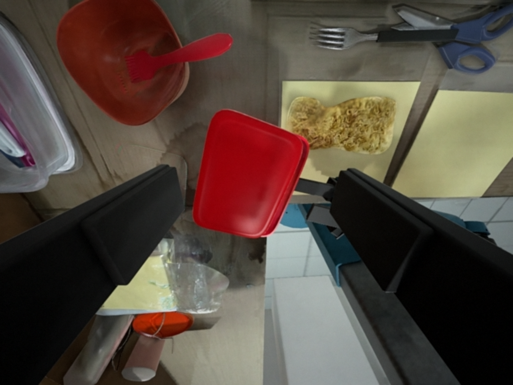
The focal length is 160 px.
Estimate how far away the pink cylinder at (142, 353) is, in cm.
57.1
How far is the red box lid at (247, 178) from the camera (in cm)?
20.3
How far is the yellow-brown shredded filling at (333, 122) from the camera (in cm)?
29.5
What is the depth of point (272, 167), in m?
0.203
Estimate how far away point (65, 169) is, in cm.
30.5
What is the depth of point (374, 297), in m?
0.454
